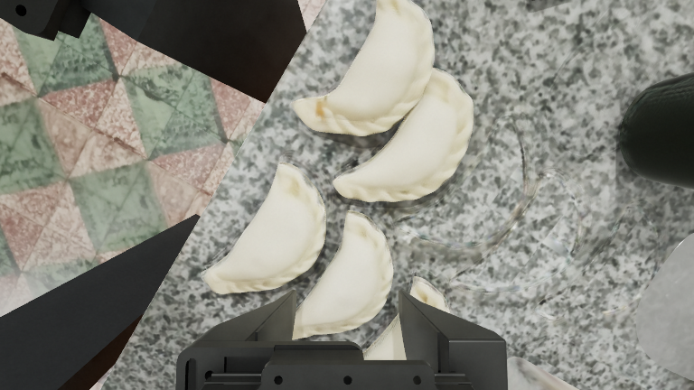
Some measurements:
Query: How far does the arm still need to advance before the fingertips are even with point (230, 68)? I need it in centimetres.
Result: Approximately 14 centimetres.
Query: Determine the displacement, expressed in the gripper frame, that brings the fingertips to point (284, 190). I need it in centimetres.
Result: Left by 4 centimetres, up by 7 centimetres, forward by 1 centimetre.
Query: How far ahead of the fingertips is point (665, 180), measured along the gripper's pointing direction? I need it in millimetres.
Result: Approximately 8 millimetres.
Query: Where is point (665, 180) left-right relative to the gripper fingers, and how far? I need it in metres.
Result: Right by 0.20 metres.
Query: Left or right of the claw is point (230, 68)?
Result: Left.
